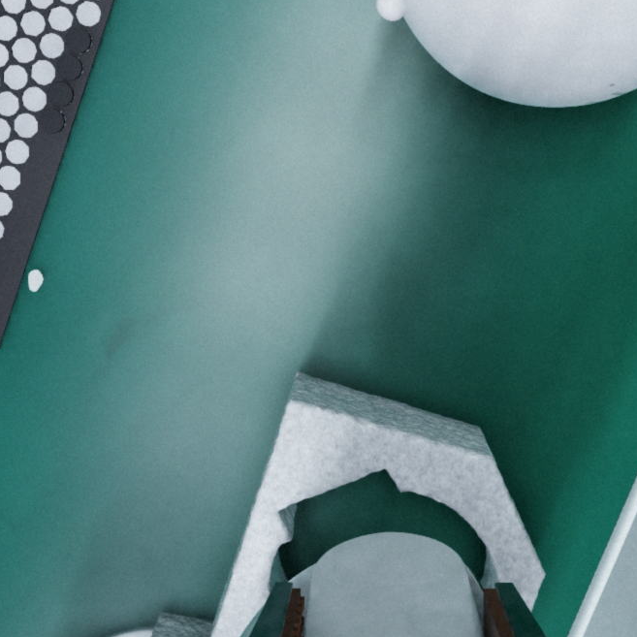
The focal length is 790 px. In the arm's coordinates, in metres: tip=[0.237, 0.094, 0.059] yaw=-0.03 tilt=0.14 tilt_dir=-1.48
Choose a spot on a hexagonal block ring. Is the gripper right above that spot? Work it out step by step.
Hexagonal block ring: at (372, 429)
Where the gripper would land: (380, 457)
Offset right in the picture ≈ -0.003 m
Offset up in the picture ≈ 0.011 m
Picture right, in the arm's axes = (cos(yaw), sin(yaw)) = (cos(-0.03), sin(-0.03)) = (1.000, -0.030)
Picture up, in the arm's axes = (-sin(yaw), cos(yaw)) = (0.030, 1.000)
Move = offset right * picture right + offset up * picture up = -0.003 * (1.000, -0.030) + 0.011 * (0.030, 1.000) = (-0.003, 0.011) m
Goal = tip + move = (0.237, 0.094) + (-0.003, 0.011) = (0.234, 0.105) m
Distance to move = sqrt((-0.003)^2 + 0.011^2) = 0.011 m
Lined up (within 0.02 m)? 0.011 < 0.02, so yes
